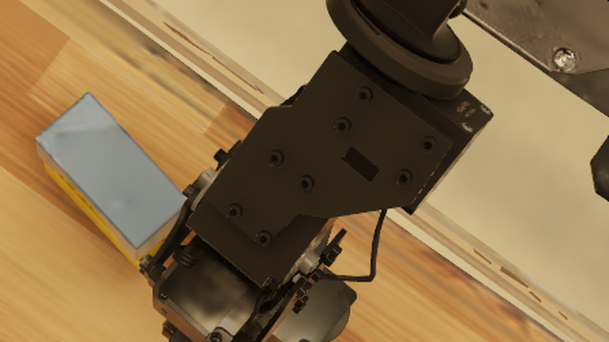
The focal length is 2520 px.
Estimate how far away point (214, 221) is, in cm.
76.6
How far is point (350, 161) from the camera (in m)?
0.75
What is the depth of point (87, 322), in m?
1.04
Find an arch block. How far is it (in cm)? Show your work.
Position in the image: (141, 202)
Edges: (85, 199), (141, 148)
Span in pixels = √((141 - 85)² + (199 - 148)²) = 76 px
True span ≈ 3.0 cm
Distance from the camera = focal length × true span / span in pixels = 2520 × 3.0 / 76 = 99.5 cm
